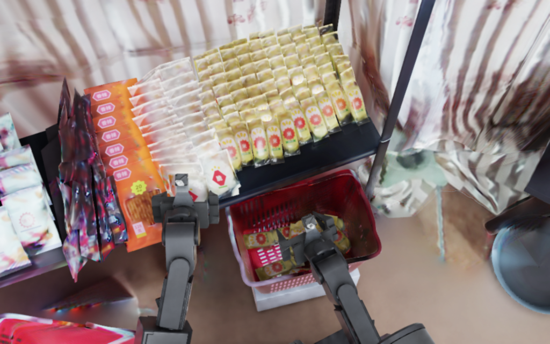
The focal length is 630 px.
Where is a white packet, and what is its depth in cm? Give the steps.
Pixel: (23, 208)
Edges: (19, 190), (42, 252)
Apparent span = √((42 - 19)² + (252 - 190)²) = 66 px
Physical span ≈ 15.4 cm
Depth = focal length × physical span / apparent span = 630 × 15.4 / 66 = 147.0 cm
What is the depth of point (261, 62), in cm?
159.5
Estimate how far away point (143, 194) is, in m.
1.50
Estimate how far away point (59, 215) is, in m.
1.45
